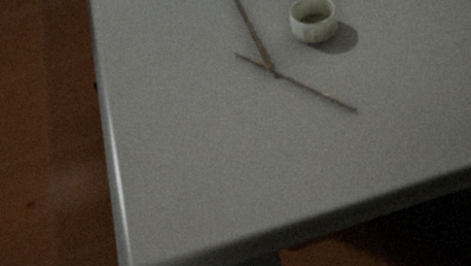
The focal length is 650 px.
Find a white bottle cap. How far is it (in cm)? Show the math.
Pixel: (322, 15)
Endpoints: (290, 21), (336, 17)
Size in pixels = √((336 - 290)² + (21 - 17)²) = 46 px
True size ≈ 3.1 cm
Depth = focal length · true size / size in pixels = 650 · 3.1 / 46 = 43.8 cm
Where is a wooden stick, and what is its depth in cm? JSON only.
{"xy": [260, 48], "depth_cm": 44.0}
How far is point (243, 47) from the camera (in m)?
0.45
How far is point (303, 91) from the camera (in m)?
0.41
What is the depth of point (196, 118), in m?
0.41
